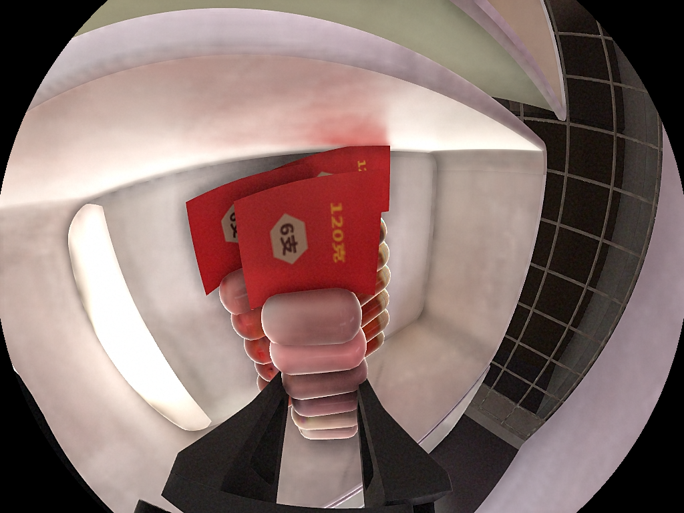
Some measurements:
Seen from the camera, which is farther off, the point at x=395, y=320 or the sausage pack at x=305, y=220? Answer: the point at x=395, y=320
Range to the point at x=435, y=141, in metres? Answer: approximately 0.115 metres
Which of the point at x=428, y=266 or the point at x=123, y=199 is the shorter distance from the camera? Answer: the point at x=123, y=199
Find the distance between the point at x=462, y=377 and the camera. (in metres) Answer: approximately 0.184 metres
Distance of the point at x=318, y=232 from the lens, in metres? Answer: approximately 0.084 metres
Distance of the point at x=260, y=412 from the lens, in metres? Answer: approximately 0.075 metres
